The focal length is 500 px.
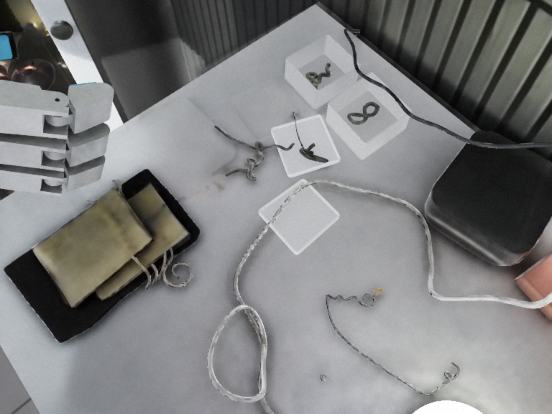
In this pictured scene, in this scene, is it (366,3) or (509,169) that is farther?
(366,3)

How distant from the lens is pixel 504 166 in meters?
0.415

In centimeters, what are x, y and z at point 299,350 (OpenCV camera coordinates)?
(1.8, 11.2, 38.8)

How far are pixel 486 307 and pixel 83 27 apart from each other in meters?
0.655

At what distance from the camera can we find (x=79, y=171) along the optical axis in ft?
1.217

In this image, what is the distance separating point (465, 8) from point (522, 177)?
0.150 metres

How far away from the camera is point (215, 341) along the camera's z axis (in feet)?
1.118

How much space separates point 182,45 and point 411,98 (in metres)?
0.677

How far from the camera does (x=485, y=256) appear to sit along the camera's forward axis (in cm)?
40.8

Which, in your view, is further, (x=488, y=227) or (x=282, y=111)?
(x=282, y=111)

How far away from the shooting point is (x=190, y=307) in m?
0.405

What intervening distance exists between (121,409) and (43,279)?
12.6cm

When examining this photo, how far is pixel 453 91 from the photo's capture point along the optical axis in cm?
49.1

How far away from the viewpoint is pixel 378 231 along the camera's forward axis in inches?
17.07

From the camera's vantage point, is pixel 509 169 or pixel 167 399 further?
pixel 509 169

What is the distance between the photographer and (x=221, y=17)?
0.814m

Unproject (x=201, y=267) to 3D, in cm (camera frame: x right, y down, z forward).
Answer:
(-6.3, 5.1, 42.1)
